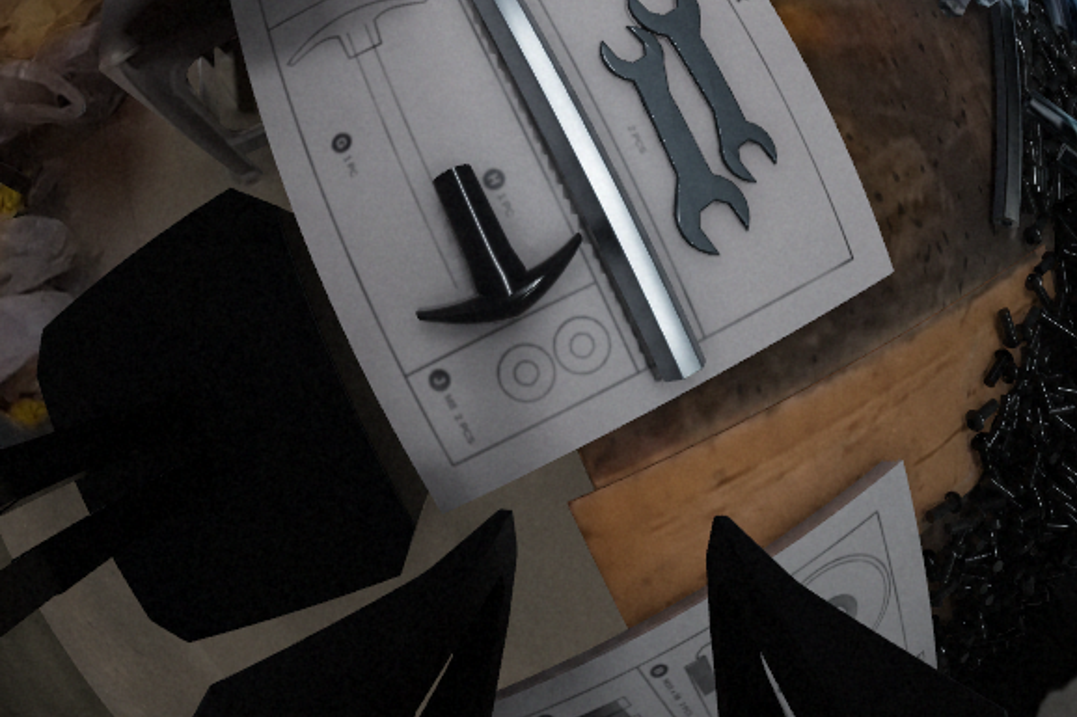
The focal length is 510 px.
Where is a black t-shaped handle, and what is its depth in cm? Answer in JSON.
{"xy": [468, 207], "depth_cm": 15.9}
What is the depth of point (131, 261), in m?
0.53
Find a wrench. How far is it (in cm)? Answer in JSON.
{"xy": [694, 198], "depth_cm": 18.8}
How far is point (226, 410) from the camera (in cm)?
57.5
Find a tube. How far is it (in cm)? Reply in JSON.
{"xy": [494, 8], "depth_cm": 15.6}
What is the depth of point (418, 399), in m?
0.18
